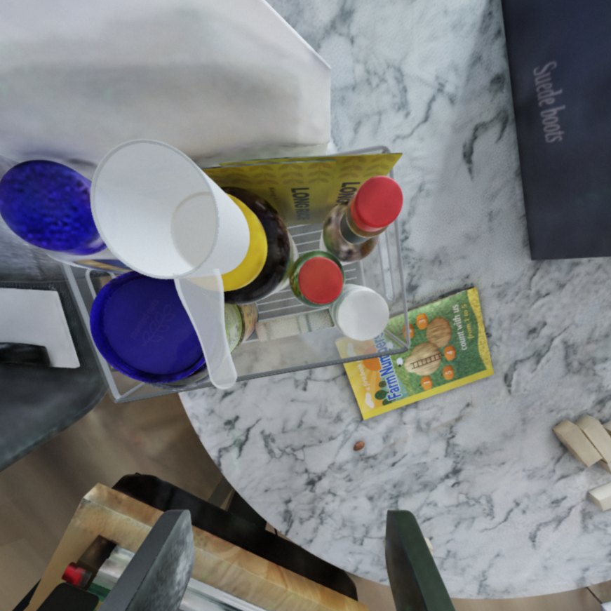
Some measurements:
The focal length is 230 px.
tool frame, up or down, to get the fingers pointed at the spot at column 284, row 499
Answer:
down
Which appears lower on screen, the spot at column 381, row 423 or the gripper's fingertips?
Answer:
the gripper's fingertips
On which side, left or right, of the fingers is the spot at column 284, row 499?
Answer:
left
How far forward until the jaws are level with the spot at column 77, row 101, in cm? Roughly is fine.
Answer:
4 cm
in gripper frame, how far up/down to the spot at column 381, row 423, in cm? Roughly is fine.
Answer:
13 cm down
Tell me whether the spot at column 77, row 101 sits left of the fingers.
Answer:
yes
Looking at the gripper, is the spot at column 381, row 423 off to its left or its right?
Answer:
right
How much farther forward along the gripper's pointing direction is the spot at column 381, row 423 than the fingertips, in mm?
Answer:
251 mm
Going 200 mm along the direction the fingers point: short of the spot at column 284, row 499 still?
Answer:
yes
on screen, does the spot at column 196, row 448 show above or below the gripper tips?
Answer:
above
